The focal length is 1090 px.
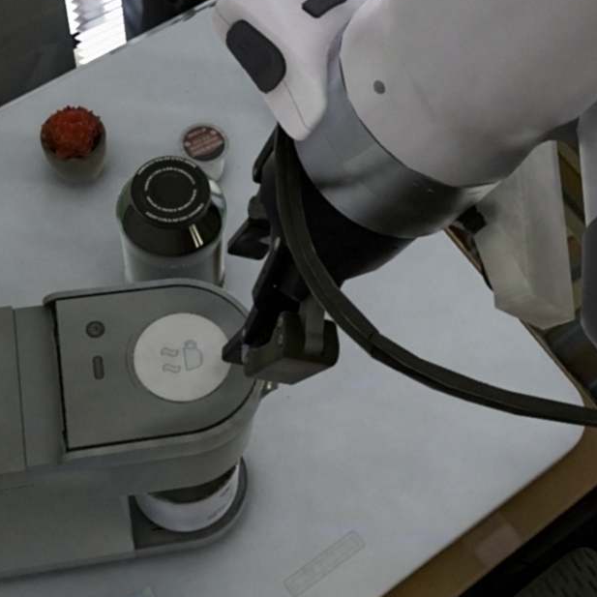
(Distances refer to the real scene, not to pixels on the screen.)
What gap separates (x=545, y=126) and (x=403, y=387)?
66.0 centimetres

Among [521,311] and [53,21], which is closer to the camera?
[521,311]

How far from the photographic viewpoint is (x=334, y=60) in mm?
418

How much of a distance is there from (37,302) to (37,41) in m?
0.79

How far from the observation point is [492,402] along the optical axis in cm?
37.4

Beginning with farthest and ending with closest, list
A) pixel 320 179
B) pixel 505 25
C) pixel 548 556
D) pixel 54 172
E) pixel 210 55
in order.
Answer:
pixel 548 556
pixel 210 55
pixel 54 172
pixel 320 179
pixel 505 25

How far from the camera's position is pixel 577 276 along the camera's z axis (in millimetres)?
1152

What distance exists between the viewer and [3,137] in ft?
3.63

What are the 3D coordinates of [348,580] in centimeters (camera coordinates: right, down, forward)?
(4.4, 24.5, 94.3)

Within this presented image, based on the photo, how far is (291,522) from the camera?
96.1 cm

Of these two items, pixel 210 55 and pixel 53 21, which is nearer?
pixel 210 55

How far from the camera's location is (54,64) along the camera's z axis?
1768mm

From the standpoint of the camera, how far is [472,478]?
0.99m

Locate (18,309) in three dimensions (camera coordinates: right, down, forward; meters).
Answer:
(-0.179, 0.007, 0.711)

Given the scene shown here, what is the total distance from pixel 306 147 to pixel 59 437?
0.32m

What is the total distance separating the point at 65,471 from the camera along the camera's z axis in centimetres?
68.9

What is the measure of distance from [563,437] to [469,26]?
2.385 ft
